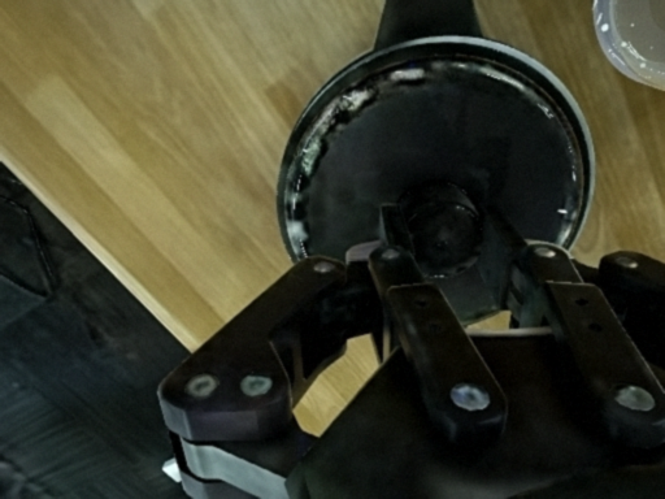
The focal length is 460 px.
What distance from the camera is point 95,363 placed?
1.307 m

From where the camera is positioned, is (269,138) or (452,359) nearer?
(452,359)

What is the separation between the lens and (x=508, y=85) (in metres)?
0.156

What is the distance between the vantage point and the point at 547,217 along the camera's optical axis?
0.177 meters

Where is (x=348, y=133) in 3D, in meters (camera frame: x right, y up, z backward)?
(0.006, 0.041, -0.165)

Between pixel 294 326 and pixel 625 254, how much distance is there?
0.294ft

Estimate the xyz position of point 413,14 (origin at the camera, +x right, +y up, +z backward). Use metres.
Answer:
(0.028, 0.080, -0.159)

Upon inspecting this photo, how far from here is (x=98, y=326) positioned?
124.4cm

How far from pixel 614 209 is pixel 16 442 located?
180.4 cm

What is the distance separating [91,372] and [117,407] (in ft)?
0.475

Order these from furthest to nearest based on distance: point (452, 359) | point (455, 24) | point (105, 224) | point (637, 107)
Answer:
point (105, 224) → point (637, 107) → point (455, 24) → point (452, 359)

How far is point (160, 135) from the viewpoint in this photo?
24.0cm

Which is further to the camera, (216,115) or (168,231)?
(168,231)

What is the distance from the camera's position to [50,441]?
4.825 feet

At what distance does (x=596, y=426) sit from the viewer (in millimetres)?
75

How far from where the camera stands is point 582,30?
210 mm

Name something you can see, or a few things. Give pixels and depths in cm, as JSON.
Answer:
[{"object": "pot", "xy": [440, 18], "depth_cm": 16.0}]

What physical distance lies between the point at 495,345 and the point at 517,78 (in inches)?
4.04
